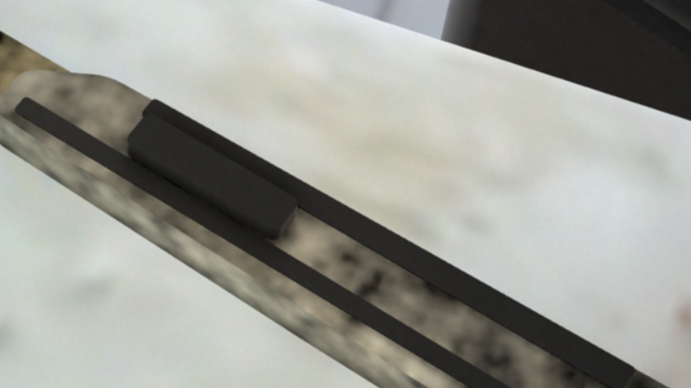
Need depth of the point at (588, 374) from the camera.
1) 0.052 m
2) 0.214 m
3) 0.433 m
4) 0.106 m
3

What's the depth of the point at (185, 175) in this frame?
1) 0.054 m
2) 0.442 m
3) 0.220 m
4) 0.109 m
2

Please tell me the depth of the point at (433, 343) as seen from the camera.
1) 1.968 m
2) 4.196 m
3) 0.924 m
4) 0.433 m
4

